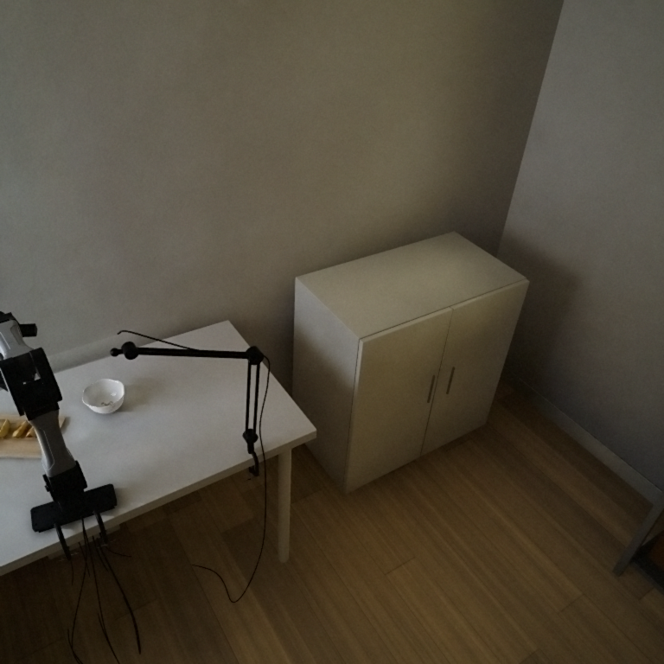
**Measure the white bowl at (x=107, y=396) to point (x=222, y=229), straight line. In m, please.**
Approximately 0.64 metres.

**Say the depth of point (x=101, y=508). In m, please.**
About 1.51 metres from the camera.

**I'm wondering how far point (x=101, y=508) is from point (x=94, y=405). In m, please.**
Straight line: 0.39 metres.

